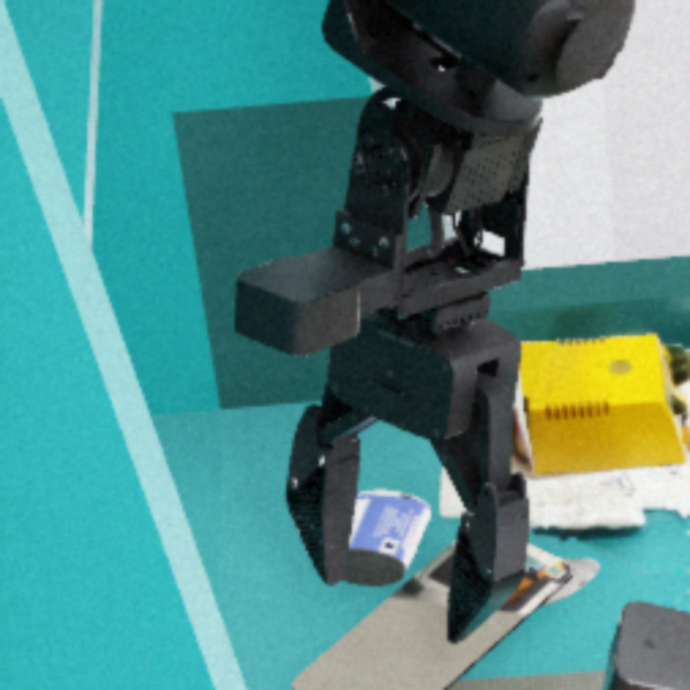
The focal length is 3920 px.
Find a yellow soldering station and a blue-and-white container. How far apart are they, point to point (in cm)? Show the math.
Yellow soldering station: at (593, 421), depth: about 210.5 cm
Blue-and-white container: at (380, 522), depth: about 208.8 cm
Offset across the image: about 12.5 cm
Depth offset = 210.5 - 208.8 = 1.7 cm
Distance = sqrt(offset across the image^2 + depth offset^2) = sqrt(12.5^2 + 1.7^2) = 12.6 cm
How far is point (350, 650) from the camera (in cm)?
204.3
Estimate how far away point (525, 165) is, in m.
1.93
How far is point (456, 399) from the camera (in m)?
1.92
